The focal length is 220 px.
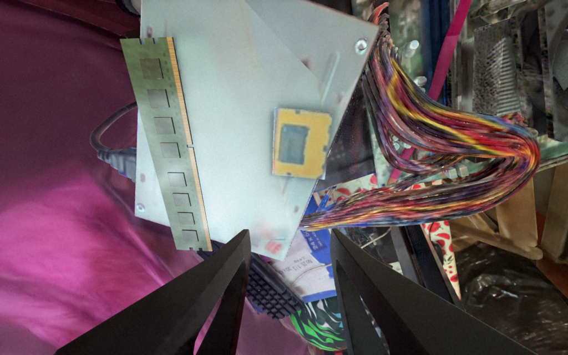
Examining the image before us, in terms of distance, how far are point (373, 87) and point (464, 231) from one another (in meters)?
1.05

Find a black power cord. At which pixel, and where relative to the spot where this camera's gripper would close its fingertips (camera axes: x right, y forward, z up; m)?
(117, 115), offset (-0.174, 0.111, 0.095)

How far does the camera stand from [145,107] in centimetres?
11.9

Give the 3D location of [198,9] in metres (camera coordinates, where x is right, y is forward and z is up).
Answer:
(-0.039, 0.101, 0.078)

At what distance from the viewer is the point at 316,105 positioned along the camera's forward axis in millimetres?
113

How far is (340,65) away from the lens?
105 millimetres

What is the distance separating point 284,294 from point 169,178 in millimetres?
491

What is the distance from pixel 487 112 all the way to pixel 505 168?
0.07 meters

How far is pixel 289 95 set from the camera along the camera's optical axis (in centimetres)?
11.2

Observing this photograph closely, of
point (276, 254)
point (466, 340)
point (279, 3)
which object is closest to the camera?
point (466, 340)

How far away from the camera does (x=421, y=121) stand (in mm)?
88

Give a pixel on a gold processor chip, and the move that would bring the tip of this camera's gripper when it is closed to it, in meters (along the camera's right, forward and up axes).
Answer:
(308,141), offset (0.010, 0.005, 0.051)

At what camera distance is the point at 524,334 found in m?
0.67

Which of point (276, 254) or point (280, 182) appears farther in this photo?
point (276, 254)

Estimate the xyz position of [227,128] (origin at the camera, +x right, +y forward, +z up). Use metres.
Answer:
(-0.032, 0.122, 0.027)

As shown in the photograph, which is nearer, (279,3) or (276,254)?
(279,3)

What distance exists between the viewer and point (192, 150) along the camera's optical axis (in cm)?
12.7

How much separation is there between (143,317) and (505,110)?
0.21m

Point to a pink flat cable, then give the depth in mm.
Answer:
[441, 74], 146 mm

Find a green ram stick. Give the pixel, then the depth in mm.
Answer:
[158, 71], 111 mm

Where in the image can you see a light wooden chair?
(520, 232)

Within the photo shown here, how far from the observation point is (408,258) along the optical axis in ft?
1.11
